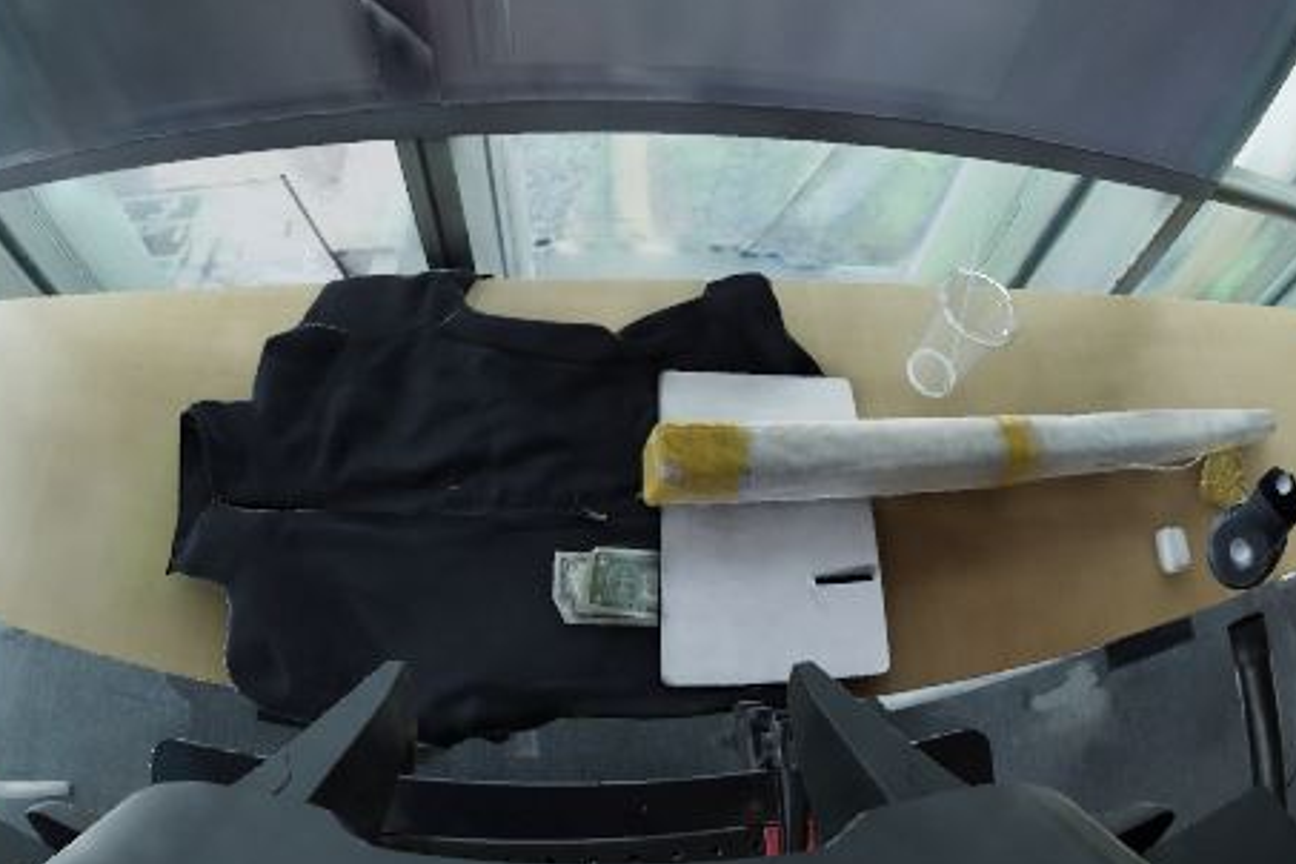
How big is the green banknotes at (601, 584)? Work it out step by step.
True size: about 8.5 cm
Opposite edges: (555, 583), (657, 587)
Size in the image = sqrt((657 - 555)^2 + (587 - 583)^2) = 102 px
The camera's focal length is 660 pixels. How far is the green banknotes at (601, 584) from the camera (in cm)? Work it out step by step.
Distance from the camera = focal length * true size / size in the image = 660 * 8.5 / 102 = 55.0 cm
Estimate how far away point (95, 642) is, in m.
0.479
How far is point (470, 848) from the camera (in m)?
0.311
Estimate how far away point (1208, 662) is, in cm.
101.9
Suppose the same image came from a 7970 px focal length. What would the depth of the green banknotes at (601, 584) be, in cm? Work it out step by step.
Distance from the camera = focal length * true size / size in the image = 7970 * 8.5 / 102 = 664.2 cm
